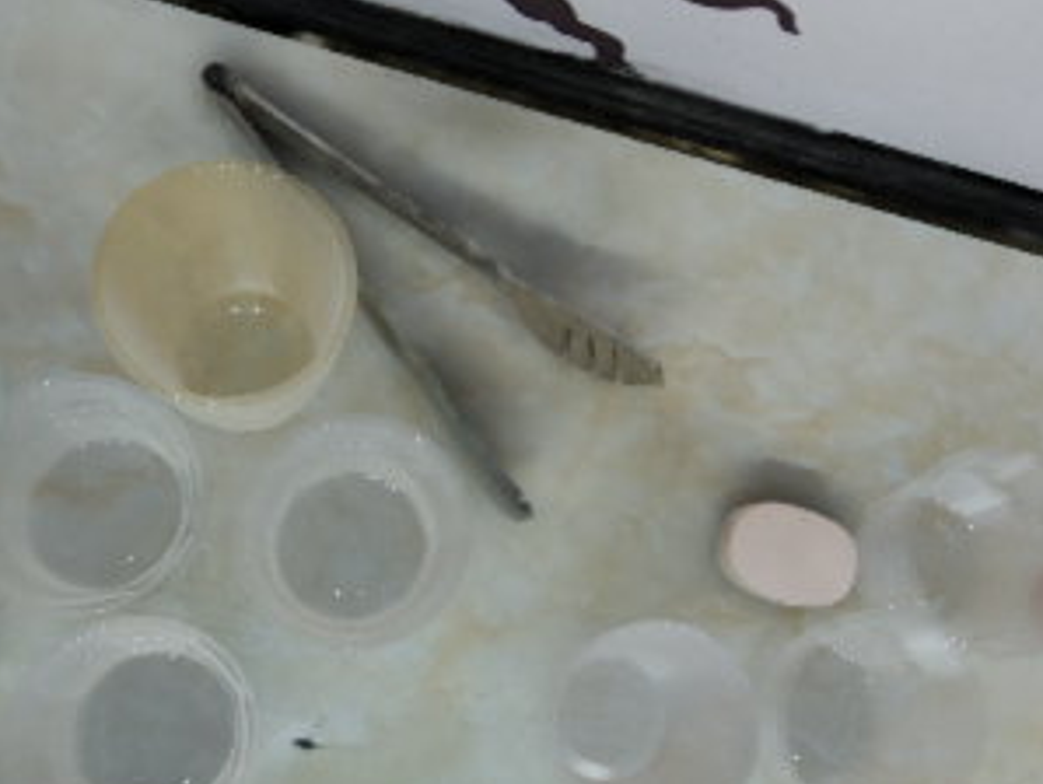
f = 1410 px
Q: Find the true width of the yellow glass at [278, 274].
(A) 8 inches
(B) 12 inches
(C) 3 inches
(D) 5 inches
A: (C) 3 inches
